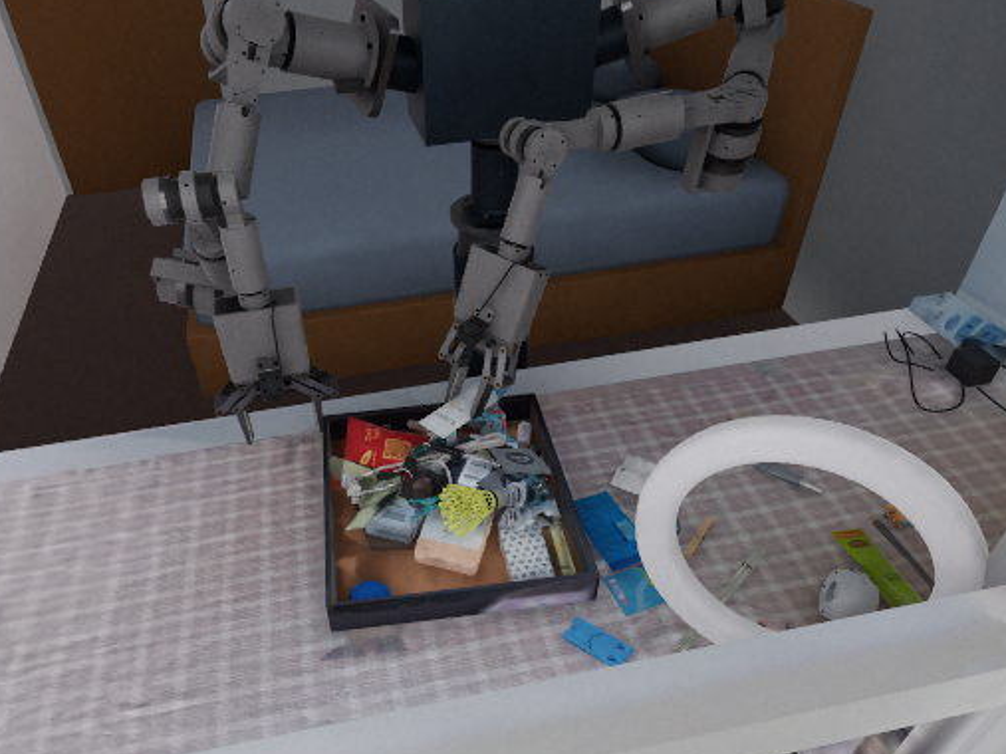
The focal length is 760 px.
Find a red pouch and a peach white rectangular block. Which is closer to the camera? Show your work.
Red pouch: pixel (360, 449), depth ≈ 107.5 cm
Peach white rectangular block: pixel (431, 546), depth ≈ 95.7 cm
Compare the depths: 95.7 < 107.5
Closer to the camera: peach white rectangular block
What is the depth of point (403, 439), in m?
1.091
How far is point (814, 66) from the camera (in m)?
2.253
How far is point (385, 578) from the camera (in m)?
0.979
